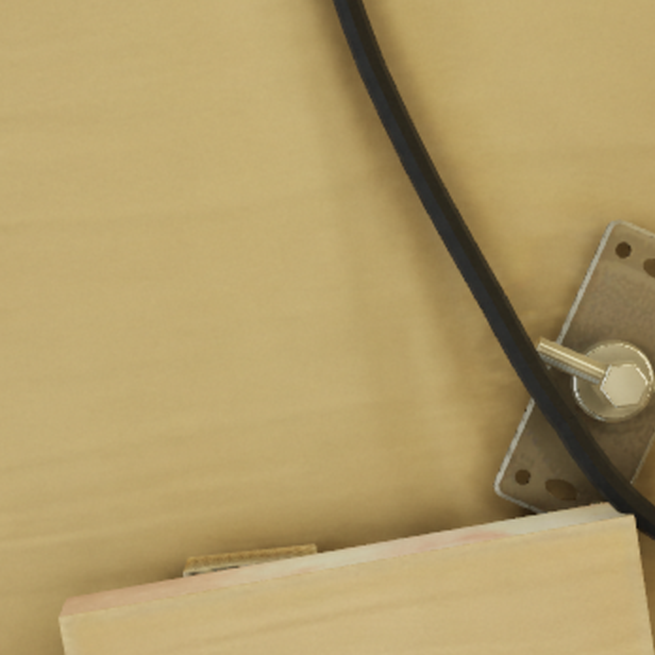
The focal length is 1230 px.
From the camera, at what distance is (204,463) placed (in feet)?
1.084

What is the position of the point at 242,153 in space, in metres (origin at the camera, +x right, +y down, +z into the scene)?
(-0.023, -0.046, 0.327)

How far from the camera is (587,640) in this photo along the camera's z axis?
304 millimetres

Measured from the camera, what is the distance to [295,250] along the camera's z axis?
0.329 m

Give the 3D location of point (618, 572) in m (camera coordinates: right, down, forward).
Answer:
(0.072, 0.061, 0.304)

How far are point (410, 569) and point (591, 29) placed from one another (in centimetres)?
15.0

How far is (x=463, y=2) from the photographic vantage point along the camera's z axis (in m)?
0.327

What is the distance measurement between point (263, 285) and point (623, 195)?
9.9 centimetres

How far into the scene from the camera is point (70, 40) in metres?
0.325

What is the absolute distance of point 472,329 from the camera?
0.330 metres

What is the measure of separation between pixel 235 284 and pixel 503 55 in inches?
3.69

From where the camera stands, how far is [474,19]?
1.072 feet

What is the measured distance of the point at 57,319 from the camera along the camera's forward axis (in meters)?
0.328
